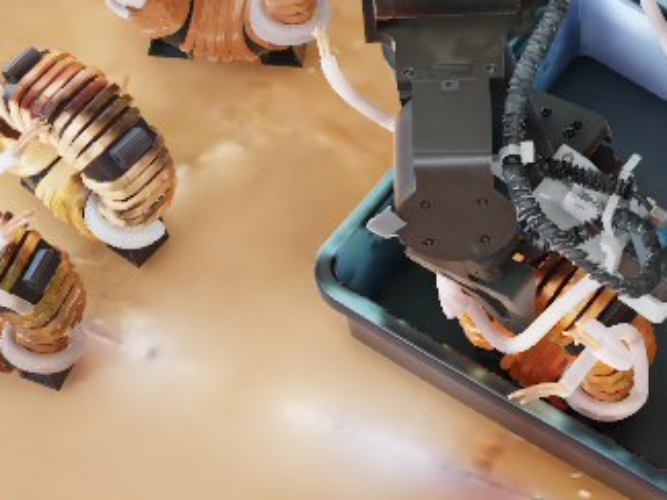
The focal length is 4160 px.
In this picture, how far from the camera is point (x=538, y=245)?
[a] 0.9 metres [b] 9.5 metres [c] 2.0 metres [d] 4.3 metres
[c] 2.0 metres
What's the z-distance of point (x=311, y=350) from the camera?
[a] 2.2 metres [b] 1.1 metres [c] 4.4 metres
[a] 2.2 metres
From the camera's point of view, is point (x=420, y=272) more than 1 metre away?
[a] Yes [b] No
[a] Yes
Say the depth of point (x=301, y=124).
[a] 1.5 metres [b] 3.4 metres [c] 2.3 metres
[c] 2.3 metres
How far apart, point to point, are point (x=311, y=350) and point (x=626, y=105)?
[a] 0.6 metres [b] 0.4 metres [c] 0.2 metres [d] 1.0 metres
[c] 0.2 metres
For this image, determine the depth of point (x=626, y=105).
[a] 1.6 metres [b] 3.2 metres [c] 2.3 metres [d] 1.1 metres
[c] 2.3 metres
